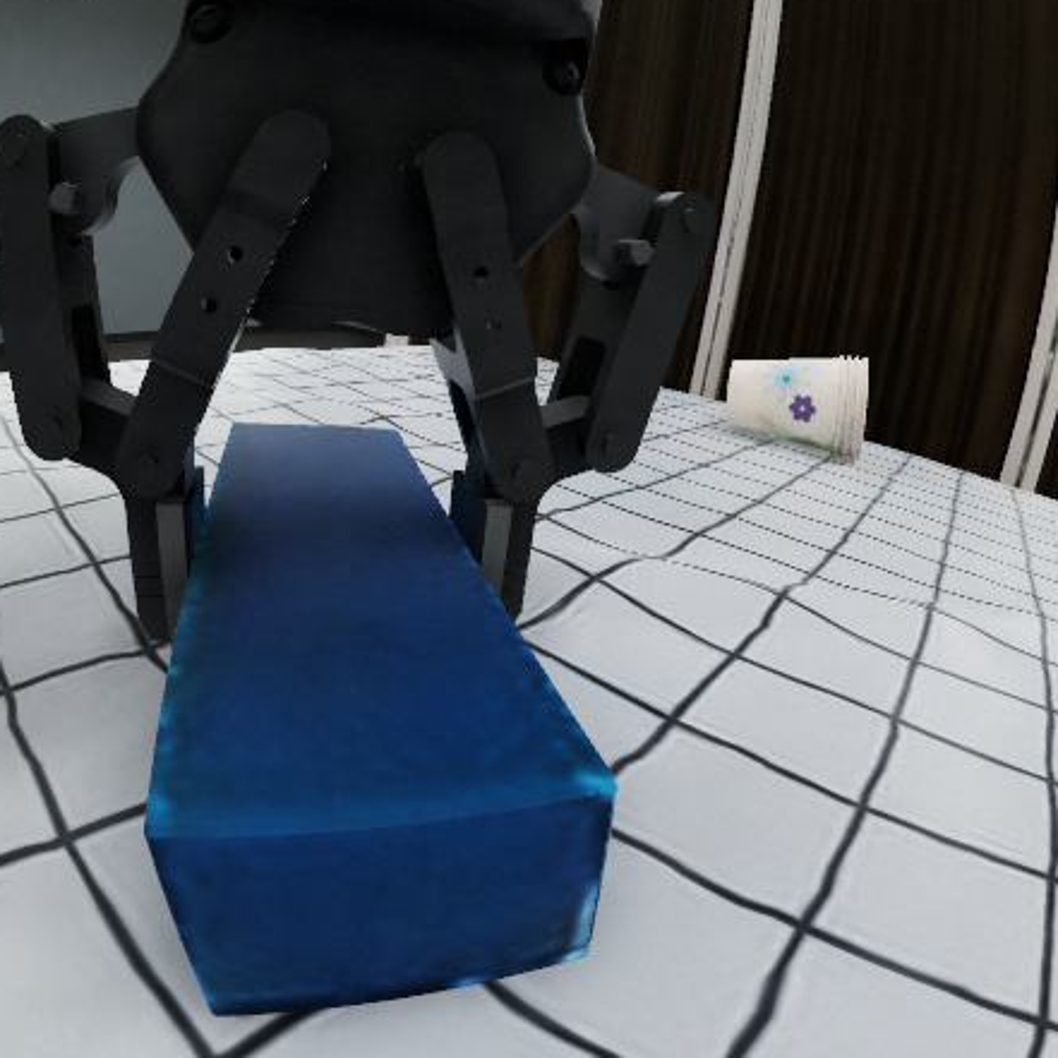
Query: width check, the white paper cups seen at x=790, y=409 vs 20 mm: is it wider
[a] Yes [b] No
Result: [a]
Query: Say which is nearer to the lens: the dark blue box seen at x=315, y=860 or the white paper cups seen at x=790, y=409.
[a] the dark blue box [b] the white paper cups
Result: [a]
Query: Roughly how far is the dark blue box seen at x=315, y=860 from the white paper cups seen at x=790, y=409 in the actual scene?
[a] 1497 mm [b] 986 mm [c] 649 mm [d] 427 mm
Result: [d]
